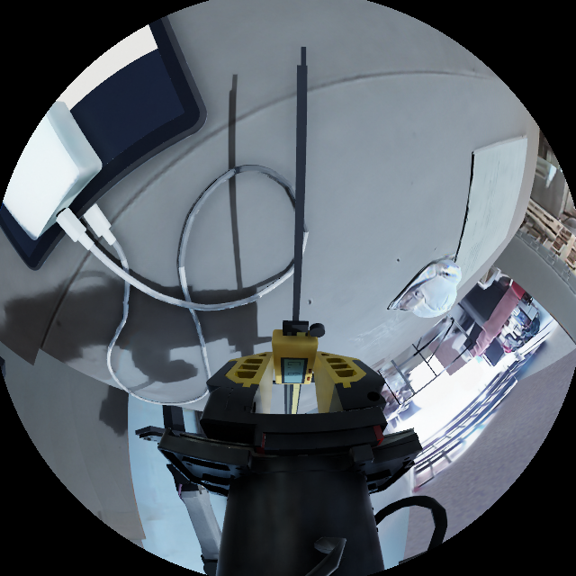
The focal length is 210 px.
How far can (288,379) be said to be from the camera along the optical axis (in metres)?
0.155

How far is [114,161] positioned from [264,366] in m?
0.139

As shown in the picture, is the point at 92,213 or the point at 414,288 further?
the point at 414,288

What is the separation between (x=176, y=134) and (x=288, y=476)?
0.145 meters

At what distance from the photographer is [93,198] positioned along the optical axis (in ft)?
0.220

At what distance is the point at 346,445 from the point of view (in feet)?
0.172

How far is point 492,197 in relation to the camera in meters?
0.207

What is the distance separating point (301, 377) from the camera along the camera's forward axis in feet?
0.500

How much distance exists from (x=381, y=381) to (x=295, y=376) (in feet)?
0.267

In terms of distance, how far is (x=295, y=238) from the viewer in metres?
0.093

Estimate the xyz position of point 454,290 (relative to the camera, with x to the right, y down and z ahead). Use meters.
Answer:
(0.271, 0.004, 0.258)

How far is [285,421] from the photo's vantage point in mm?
62

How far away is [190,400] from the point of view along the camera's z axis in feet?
0.825

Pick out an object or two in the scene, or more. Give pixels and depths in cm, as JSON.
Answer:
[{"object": "white usb plug", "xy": [71, 229], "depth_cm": 5.8}, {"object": "white plastic bag", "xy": [436, 297], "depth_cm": 25.9}, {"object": "thin flat sheet", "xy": [490, 223], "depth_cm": 25.9}, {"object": "white charging cable", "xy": [209, 192], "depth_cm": 10.0}, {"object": "yellow digital caliper", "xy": [298, 363], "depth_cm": 13.9}, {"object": "white charging plug", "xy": [93, 220], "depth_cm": 7.5}]

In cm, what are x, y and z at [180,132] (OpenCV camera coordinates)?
(-5.2, -7.4, 6.9)

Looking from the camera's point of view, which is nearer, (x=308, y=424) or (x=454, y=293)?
(x=308, y=424)

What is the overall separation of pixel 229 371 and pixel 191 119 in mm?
130

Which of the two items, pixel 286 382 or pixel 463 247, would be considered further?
pixel 463 247
